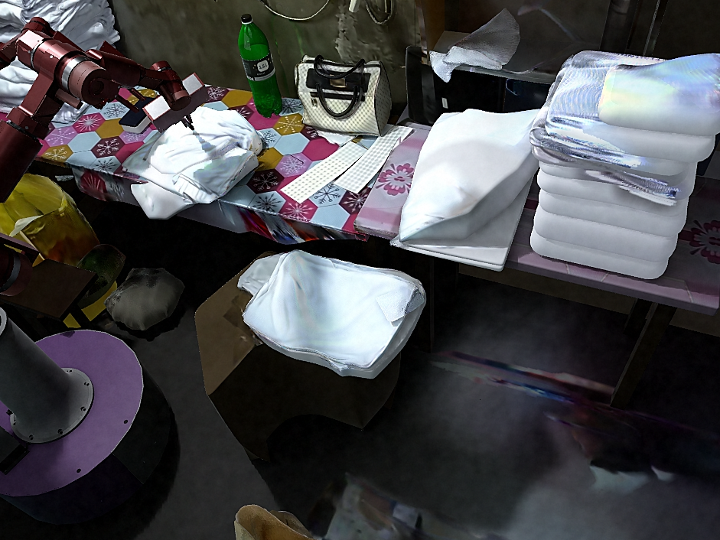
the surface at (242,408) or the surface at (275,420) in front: The surface at (242,408)
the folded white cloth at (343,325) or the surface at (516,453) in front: The folded white cloth at (343,325)
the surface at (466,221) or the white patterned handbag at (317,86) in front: The surface at (466,221)
